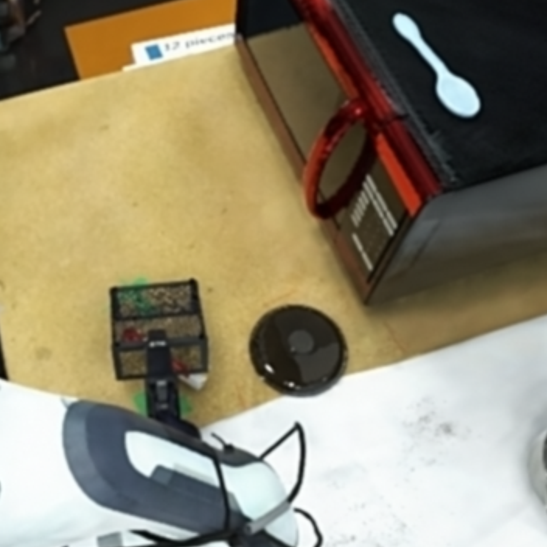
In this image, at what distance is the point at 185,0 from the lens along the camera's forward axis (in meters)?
2.131

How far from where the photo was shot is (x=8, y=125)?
0.984 meters

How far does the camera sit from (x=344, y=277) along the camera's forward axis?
93.5 centimetres

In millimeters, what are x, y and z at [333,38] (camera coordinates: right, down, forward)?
(61, -256, 745)

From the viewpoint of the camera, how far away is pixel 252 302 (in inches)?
35.56

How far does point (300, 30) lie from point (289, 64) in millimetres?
68

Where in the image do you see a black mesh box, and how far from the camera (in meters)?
(174, 285), 0.822 meters

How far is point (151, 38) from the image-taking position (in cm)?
204.8

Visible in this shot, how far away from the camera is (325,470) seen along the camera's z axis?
82.0 cm

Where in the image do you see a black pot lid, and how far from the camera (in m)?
[316,351], 0.863 m

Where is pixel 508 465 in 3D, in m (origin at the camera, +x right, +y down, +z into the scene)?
(0.264, 0.221, 0.851)

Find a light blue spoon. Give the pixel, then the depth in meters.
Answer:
(462, 104), 0.708 meters

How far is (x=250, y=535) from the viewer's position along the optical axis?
454 millimetres

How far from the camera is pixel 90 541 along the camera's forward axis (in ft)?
1.591

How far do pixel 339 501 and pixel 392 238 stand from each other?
0.308 m
